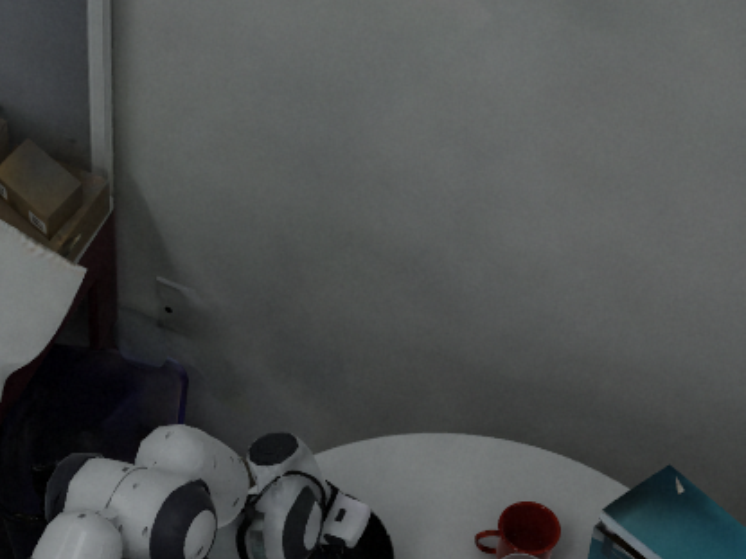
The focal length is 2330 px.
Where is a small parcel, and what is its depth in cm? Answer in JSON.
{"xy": [51, 196], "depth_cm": 372.0}
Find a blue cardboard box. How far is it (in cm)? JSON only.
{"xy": [658, 540], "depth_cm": 327.6}
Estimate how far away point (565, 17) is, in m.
3.184
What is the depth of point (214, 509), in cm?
277.7
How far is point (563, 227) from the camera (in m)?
3.505
